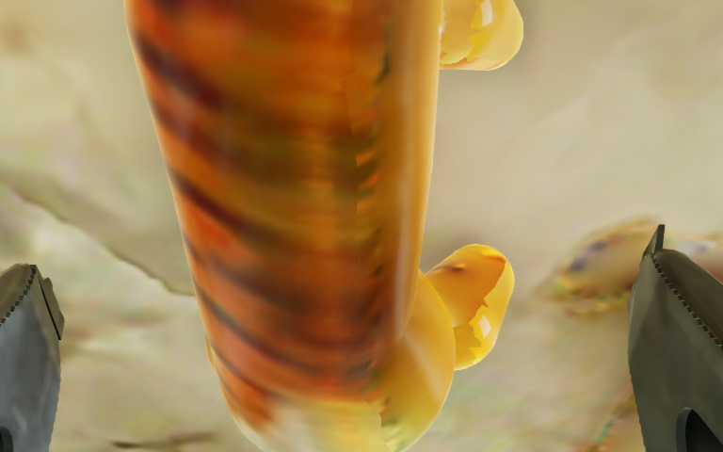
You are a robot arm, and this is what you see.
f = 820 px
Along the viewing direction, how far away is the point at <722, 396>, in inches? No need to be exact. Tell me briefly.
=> About 3 in.
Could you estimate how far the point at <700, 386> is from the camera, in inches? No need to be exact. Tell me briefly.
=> About 3 in.
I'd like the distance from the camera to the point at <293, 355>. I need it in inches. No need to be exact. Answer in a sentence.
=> It's roughly 4 in from the lens.
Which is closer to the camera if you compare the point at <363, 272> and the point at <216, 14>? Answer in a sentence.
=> It looks like the point at <216, 14> is nearer.
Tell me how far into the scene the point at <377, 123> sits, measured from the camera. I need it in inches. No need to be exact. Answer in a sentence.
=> The camera is 3 in from the point at <377, 123>.
